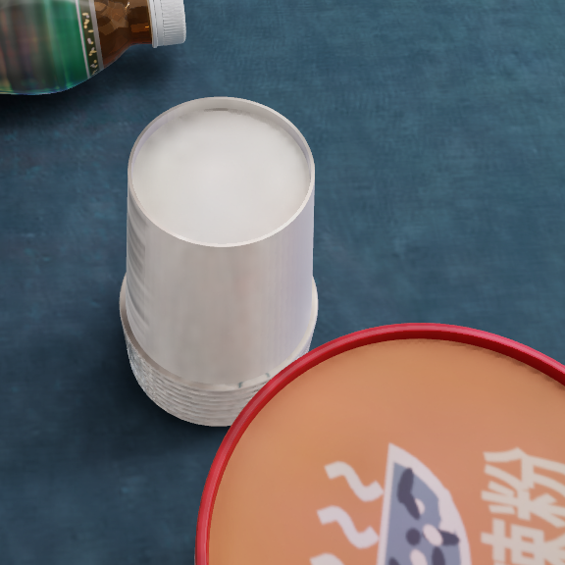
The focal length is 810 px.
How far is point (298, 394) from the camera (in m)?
0.204
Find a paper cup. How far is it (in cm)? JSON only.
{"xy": [225, 260], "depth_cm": 22.7}
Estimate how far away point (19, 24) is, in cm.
35.3
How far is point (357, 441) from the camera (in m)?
0.199
